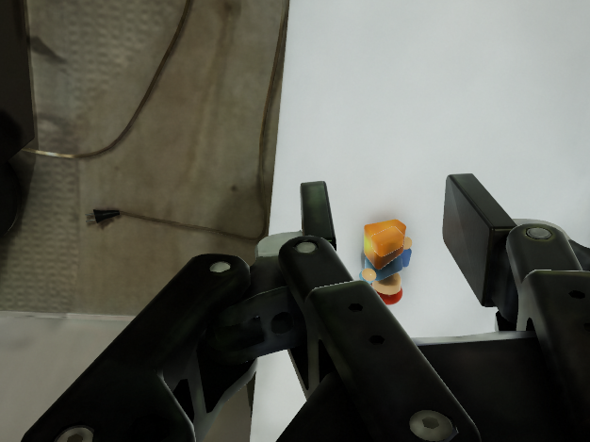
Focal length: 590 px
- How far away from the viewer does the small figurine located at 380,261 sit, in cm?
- Approximately 22.6 cm.
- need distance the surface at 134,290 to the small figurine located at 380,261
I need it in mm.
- Approximately 948 mm.
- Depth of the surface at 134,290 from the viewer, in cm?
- Approximately 110.5 cm.
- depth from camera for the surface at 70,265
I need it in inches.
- Approximately 42.3 in.
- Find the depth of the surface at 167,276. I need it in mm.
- Approximately 1095 mm.
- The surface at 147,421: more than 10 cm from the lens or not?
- No.
